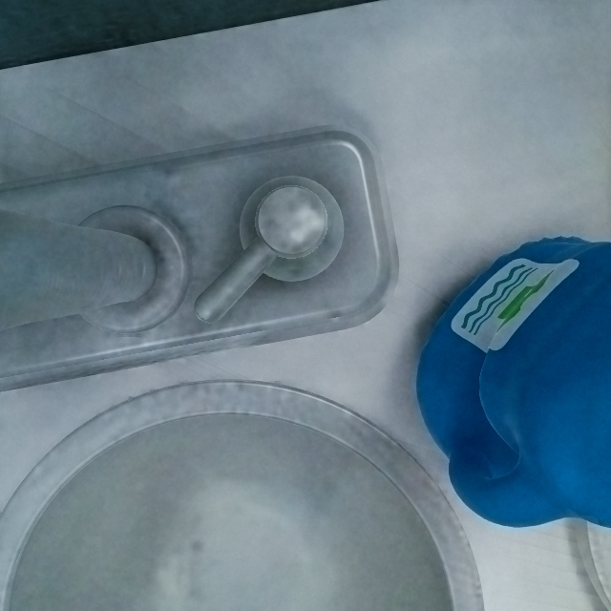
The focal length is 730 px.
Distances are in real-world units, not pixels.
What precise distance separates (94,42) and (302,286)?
0.313 feet

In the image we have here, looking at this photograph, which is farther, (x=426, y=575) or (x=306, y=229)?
(x=426, y=575)

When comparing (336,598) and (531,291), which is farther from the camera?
(336,598)

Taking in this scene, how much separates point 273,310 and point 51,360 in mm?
66

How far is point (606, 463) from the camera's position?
0.417ft

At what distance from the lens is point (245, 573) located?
0.946 feet

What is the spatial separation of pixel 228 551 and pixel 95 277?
18.1 centimetres

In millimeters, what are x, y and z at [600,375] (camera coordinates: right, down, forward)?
(52, 12, 129)

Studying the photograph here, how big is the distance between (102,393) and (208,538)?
0.302 ft

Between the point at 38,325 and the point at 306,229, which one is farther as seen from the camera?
the point at 38,325

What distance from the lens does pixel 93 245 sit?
0.14m

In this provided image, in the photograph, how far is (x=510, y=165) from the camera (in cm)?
22.5

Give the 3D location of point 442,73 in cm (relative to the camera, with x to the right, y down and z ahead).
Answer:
(4.2, -7.1, 22.3)

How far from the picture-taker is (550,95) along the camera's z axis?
8.81 inches

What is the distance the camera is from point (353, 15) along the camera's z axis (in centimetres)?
22.2

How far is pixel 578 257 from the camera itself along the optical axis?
0.17 metres

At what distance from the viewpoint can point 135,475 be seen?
0.859 feet
